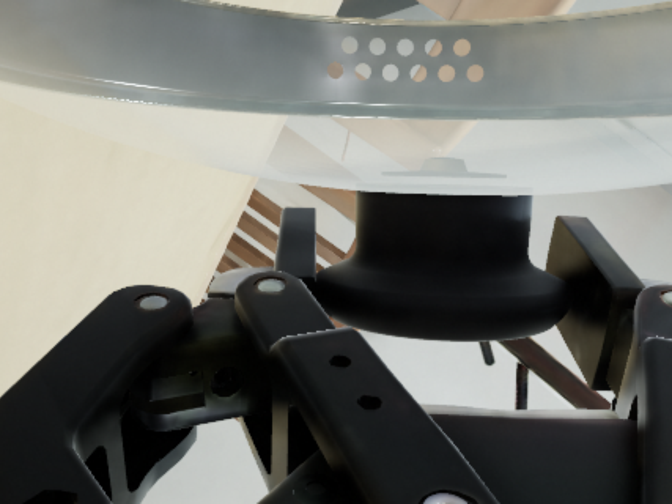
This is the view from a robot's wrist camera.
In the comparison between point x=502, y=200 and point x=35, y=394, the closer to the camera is point x=35, y=394.
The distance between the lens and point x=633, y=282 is 13.1 cm.
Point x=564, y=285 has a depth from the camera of 14.4 cm.
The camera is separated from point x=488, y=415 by 9.5 cm.
